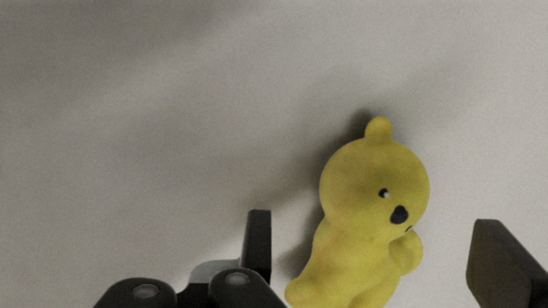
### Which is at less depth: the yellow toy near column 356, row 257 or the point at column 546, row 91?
yellow toy near column 356, row 257

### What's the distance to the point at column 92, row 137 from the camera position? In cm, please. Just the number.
19.5

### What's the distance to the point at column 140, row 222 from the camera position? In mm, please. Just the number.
216

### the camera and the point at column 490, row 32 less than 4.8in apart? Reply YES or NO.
NO.

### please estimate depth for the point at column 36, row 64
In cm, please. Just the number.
17.8

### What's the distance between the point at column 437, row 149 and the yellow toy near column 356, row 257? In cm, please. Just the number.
7.6

